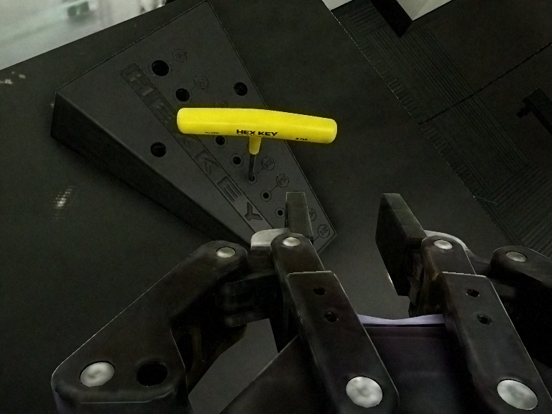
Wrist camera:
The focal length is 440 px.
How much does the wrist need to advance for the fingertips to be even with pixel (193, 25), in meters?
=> 0.186 m
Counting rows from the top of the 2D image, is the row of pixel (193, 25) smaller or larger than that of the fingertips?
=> smaller
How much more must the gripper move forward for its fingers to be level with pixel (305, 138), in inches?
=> 2.4 in
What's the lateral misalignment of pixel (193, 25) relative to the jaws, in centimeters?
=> 8.0 cm to the left
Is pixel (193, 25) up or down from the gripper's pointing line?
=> up
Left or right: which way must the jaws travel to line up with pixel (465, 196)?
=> right
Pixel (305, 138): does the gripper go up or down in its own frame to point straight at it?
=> up
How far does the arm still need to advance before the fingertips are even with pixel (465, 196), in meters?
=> 0.196 m
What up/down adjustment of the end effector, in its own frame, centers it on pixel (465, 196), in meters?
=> 0.079 m down
